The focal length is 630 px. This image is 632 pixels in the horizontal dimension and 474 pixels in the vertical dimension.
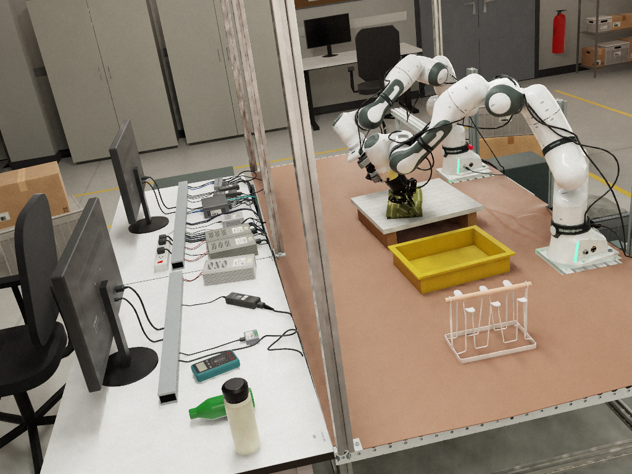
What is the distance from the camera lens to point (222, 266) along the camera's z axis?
2.46 meters

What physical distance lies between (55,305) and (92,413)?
3.436ft

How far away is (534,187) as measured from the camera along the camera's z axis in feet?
13.56

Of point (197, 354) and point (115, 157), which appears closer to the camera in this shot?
point (197, 354)

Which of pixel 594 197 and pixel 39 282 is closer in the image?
pixel 39 282

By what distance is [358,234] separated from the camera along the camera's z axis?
2688mm

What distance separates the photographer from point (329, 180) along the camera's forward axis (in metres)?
3.37

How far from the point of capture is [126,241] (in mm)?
2996

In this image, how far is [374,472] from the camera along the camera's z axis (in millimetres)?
2451

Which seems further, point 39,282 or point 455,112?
point 39,282

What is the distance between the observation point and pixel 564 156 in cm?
203.1

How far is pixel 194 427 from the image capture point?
170.0 centimetres

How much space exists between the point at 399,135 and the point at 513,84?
426 mm

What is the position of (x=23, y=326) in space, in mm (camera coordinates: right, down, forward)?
(-1333, 410, 2884)

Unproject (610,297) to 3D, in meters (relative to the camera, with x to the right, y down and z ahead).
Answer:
(0.931, 0.192, 2.000)

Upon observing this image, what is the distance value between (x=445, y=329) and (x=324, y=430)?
0.55 m

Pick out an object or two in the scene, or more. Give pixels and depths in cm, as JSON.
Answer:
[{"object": "green bottle", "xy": [213, 410], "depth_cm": 169.0}, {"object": "tub", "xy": [446, 261], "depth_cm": 235.2}, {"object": "white wire rack", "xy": [483, 292], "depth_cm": 178.4}, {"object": "flask", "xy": [245, 434], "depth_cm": 154.9}, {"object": "board", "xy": [441, 192], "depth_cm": 272.4}]

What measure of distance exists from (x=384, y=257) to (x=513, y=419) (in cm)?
97.3
